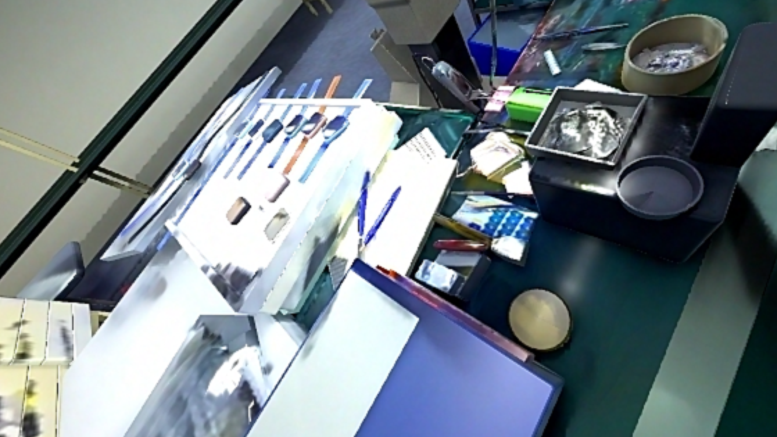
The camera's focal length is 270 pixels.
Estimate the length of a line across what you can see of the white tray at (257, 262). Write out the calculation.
Physical size ≈ 35.4 cm
Edges: (206, 276), (315, 98)
Size in pixels = √((315 − 206)² + (276 − 98)²) = 209 px
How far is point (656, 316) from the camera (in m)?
0.245
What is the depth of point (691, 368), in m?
0.222
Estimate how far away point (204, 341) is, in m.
0.413
